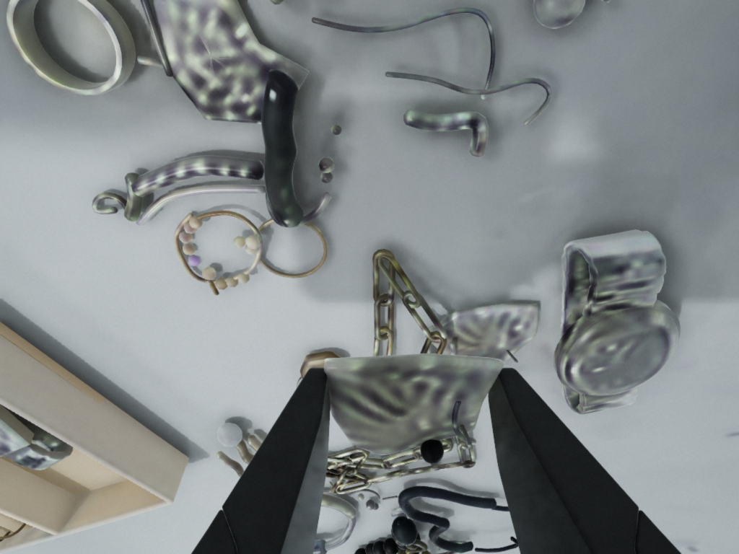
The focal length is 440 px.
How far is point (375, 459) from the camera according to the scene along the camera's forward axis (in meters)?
0.207

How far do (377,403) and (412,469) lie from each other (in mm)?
133

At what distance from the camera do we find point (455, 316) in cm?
14.9

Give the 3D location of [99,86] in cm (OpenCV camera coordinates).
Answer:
(-6.1, -4.3, 9.9)

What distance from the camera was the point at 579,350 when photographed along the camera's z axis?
0.453 ft

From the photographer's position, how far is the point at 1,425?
0.535 ft

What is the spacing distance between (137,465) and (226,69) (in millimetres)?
163

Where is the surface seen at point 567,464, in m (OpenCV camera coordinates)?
(0.032, 0.031, 0.071)

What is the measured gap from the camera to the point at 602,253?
121 millimetres

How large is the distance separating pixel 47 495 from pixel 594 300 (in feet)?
0.830

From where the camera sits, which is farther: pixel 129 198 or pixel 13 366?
pixel 13 366

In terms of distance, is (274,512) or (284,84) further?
(284,84)

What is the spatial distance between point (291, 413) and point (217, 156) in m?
0.069

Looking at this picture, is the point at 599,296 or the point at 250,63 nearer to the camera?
the point at 250,63

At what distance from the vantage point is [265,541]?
0.198 ft

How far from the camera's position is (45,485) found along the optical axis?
0.686 ft

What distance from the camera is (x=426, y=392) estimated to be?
0.310 ft
